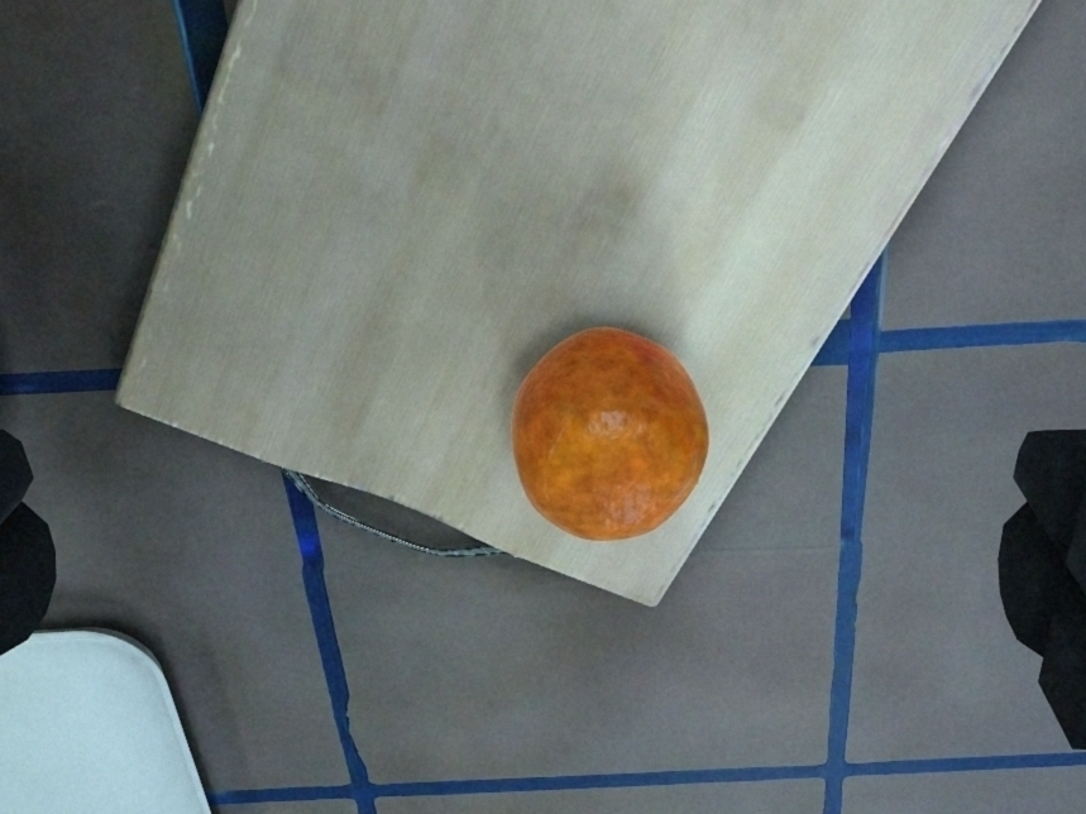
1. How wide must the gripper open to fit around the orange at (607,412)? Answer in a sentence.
The real-world width of the orange at (607,412) is close to 7.3 cm.
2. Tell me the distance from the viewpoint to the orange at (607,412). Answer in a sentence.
The camera's distance to the orange at (607,412) comes out to 33.8 cm.
